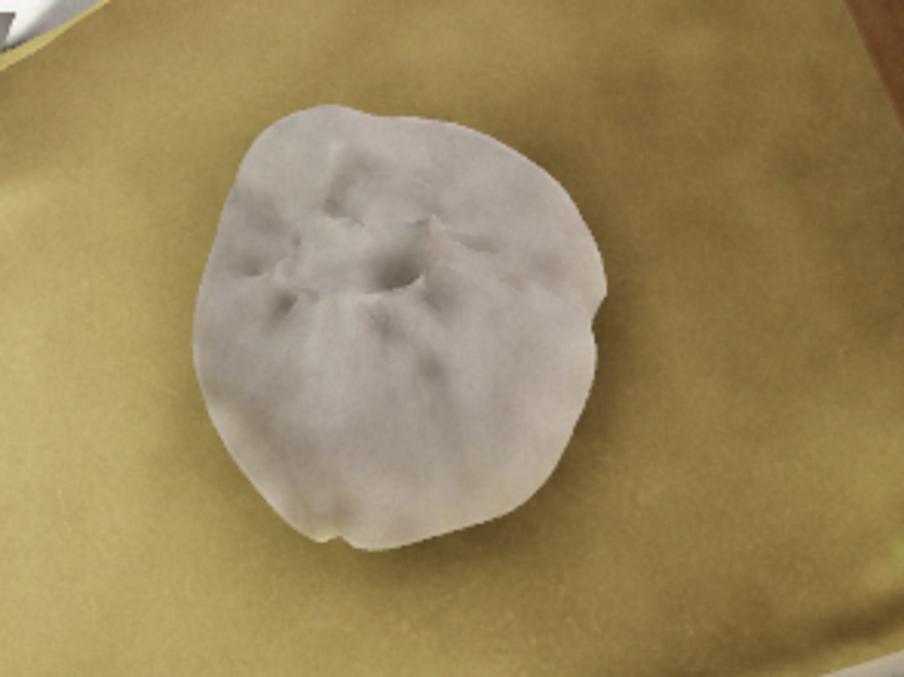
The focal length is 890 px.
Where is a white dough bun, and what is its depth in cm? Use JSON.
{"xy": [421, 323], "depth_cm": 6.8}
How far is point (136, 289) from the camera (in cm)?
9.8
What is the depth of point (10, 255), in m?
0.10
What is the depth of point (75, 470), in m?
0.09
